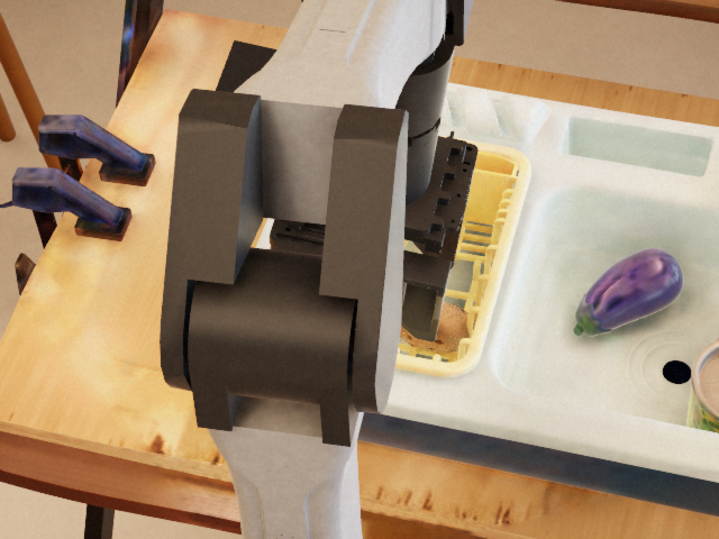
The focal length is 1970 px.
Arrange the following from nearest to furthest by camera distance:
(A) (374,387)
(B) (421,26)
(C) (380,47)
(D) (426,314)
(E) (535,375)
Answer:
(A) (374,387) < (C) (380,47) < (B) (421,26) < (D) (426,314) < (E) (535,375)

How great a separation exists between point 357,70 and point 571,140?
484 mm

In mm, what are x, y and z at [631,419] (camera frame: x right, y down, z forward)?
(155, 85, 1123)

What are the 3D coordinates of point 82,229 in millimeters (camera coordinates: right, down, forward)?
(-188, -27, 1335)

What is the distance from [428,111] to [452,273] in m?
0.244

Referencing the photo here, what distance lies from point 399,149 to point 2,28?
1.391m

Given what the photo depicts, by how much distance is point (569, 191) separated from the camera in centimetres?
124.3

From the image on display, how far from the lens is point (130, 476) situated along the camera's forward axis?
4.035ft

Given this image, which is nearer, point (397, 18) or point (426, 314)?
point (397, 18)

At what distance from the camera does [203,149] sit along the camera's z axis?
78.6 cm

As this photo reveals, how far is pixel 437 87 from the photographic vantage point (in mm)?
1029

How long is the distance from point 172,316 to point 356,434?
0.319 feet

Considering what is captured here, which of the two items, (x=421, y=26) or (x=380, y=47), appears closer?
(x=380, y=47)

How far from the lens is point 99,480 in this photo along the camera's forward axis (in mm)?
1230

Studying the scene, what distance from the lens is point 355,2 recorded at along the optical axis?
88.1 centimetres

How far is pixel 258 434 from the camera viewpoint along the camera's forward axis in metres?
0.830

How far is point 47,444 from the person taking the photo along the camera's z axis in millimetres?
1249
